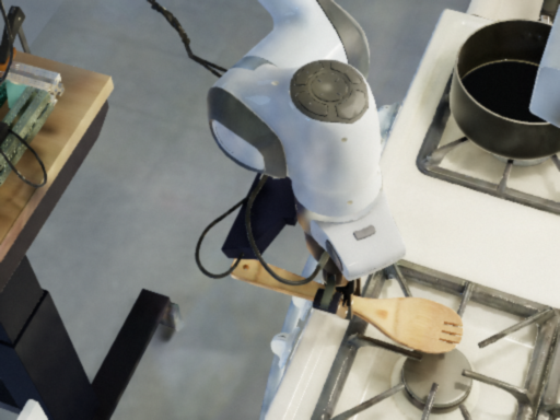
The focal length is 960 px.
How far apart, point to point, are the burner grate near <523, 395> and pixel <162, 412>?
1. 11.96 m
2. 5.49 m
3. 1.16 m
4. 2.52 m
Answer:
3.
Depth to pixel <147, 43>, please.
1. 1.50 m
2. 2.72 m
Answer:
2.
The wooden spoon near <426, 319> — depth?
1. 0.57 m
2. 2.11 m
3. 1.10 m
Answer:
3.
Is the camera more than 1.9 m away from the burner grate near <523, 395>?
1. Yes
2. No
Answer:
2.
